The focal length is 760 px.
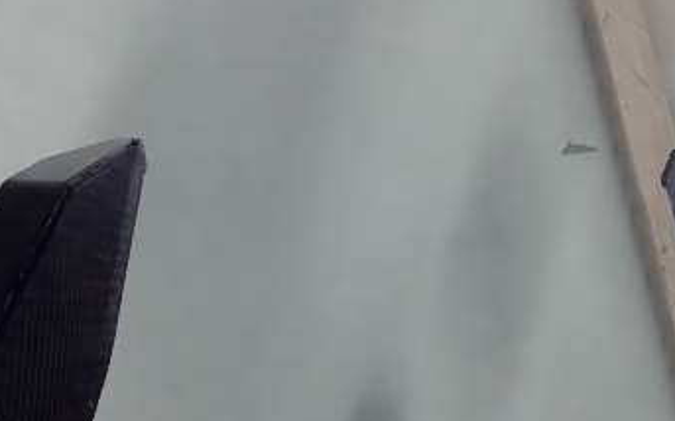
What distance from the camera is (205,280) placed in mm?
173

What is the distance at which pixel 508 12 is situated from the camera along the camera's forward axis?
172 mm

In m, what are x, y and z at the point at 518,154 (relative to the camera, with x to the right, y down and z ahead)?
(0.040, -0.013, 0.172)

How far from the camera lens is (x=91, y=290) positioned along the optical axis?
86 millimetres

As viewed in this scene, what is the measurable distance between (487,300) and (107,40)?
0.105 m

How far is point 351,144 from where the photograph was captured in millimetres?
173

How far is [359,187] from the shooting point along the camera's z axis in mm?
173

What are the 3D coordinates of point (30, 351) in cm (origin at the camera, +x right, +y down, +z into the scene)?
(-2.8, 1.3, 6.8)

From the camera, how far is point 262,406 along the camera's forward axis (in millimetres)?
174

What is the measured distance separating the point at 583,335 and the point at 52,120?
13.0cm

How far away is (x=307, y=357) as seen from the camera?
0.569 feet

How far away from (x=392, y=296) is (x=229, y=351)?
0.128 feet

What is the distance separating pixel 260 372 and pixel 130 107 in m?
0.068

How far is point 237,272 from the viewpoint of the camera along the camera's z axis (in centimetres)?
17.3

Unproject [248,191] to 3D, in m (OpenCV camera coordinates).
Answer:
(-0.021, -0.004, 0.173)

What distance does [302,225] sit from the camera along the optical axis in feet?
0.567
